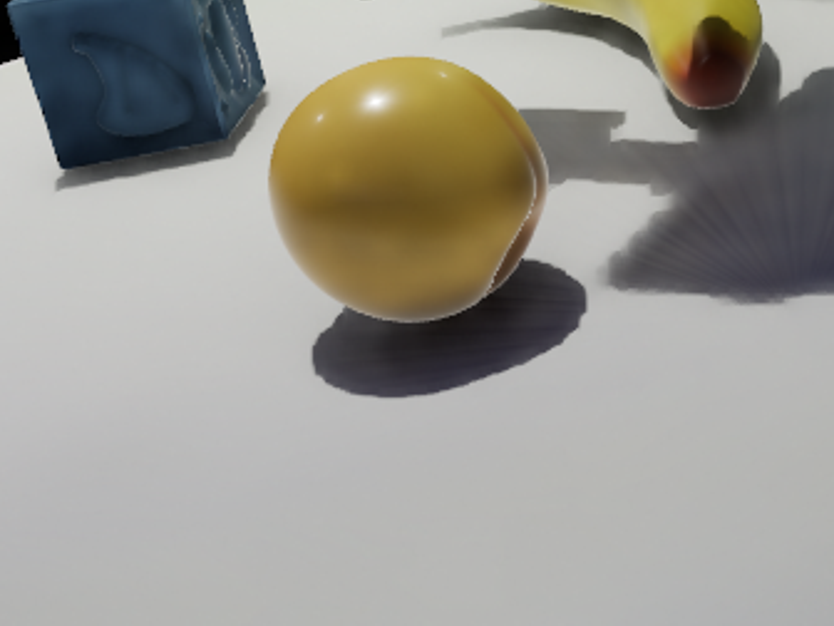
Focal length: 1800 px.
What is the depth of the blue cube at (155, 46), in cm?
59.0
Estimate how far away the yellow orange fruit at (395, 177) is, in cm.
38.1
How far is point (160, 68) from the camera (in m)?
0.542
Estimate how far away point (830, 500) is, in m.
0.291
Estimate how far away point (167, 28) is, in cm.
53.9
